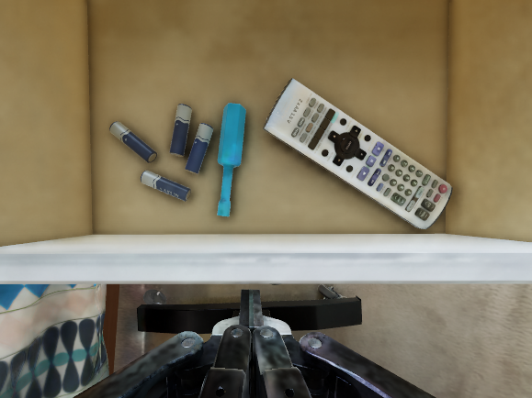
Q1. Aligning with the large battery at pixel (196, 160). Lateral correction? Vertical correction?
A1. Left by 5.3 cm and up by 9.4 cm

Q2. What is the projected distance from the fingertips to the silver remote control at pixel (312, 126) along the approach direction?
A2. 8.5 cm

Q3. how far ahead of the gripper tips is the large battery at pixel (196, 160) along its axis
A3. 9.9 cm

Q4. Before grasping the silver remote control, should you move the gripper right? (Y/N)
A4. Y

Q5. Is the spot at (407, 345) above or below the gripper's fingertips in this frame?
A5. Below

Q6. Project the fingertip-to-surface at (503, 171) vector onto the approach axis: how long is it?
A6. 5.6 cm

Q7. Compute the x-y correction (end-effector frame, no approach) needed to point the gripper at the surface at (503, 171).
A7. Right by 20.2 cm and up by 8.2 cm

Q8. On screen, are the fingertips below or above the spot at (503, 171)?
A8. Below

